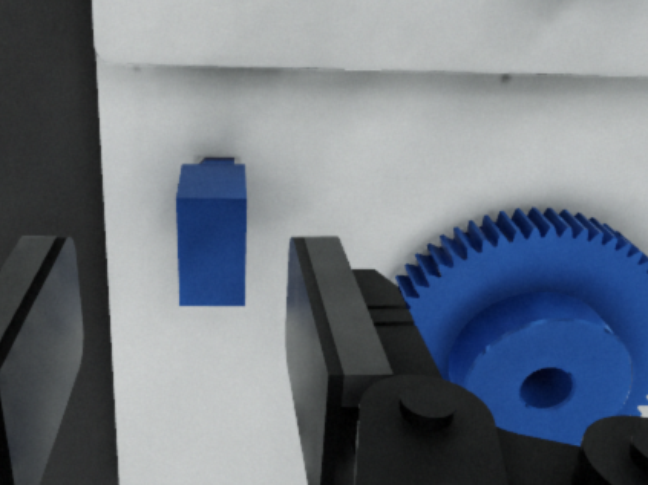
Check whether the distance from the camera to point (503, 117) is below 0.24 metres. Return a boolean.
true
In three-dimensional space, how far apart are point (85, 129) and point (503, 117), in metres? Number only.
0.084
For the log: distance between point (204, 357) and point (227, 349), in metres? Number only.
0.006
What distance is there between point (83, 205) and point (108, 367), in metres? Number only.
0.043
Which is the far one, point (85, 129) or point (108, 367)?
point (108, 367)
What is the depth value of point (83, 205), in metres? Number only.
0.152
Could you estimate how far point (95, 159) is from the camera, in metres? Number only.
0.148
